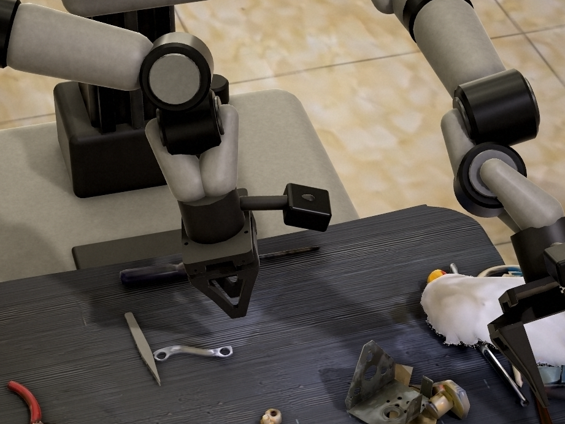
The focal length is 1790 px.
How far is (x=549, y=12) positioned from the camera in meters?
2.784

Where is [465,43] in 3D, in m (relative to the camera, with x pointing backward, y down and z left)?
(-1.582, -0.149, -0.162)

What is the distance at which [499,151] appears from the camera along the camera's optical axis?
1511mm

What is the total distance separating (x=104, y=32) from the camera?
158.0 cm

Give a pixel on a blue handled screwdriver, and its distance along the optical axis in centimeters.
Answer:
(153,271), 183.6 centimeters

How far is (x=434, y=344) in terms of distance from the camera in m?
1.761

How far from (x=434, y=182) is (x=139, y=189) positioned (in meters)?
0.515

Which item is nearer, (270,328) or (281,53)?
(270,328)

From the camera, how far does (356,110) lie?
2565mm

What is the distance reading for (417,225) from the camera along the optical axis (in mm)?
1919

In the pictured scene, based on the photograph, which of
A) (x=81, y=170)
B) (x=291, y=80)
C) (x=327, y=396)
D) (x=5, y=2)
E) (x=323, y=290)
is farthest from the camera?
(x=291, y=80)

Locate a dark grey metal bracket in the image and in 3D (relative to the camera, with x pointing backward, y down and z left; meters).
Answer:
[384,388], at (-1.704, 0.168, -0.098)

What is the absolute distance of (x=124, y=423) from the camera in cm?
167.5

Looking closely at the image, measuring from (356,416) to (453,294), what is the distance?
0.559ft

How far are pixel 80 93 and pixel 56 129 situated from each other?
107 millimetres

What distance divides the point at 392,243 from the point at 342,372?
0.212 m

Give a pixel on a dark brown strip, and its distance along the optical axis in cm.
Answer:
[545, 421], 166.6 cm

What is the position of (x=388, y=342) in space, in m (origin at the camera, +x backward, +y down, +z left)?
(-1.764, 0.129, -0.105)

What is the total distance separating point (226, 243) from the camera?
165.2cm

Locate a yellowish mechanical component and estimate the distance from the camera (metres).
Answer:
(443, 399), 1.663 metres
